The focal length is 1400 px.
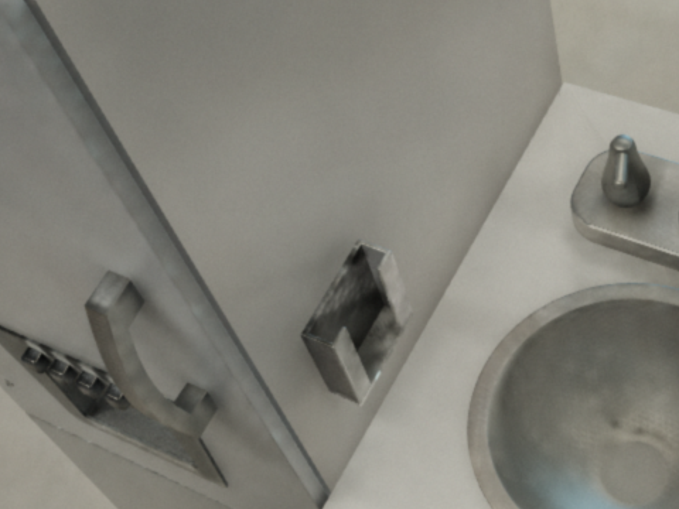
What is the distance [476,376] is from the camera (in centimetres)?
74.4

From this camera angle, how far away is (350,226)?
0.648 meters

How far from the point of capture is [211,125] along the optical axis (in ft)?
1.704

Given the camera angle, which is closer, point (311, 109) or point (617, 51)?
point (311, 109)

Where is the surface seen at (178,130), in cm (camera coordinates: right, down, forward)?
(-5.7, -4.4, 50.2)

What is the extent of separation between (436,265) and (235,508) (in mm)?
201

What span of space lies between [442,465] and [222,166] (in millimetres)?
254

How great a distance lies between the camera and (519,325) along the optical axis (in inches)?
29.60

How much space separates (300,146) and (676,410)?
0.301 m

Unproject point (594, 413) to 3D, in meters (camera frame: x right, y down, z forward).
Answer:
(0.142, 0.089, 0.776)

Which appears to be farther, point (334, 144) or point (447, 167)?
point (447, 167)

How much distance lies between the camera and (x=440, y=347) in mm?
758

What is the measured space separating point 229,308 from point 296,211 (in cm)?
5.4

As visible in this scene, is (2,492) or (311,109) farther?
(2,492)

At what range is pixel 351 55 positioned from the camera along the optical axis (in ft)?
1.957

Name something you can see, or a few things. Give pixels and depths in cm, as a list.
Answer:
- grey sink bowl (642, 465): 76.4 cm
- toy cabinet (20, 269): 62.8 cm

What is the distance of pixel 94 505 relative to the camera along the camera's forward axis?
1.266 m

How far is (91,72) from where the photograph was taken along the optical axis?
449mm
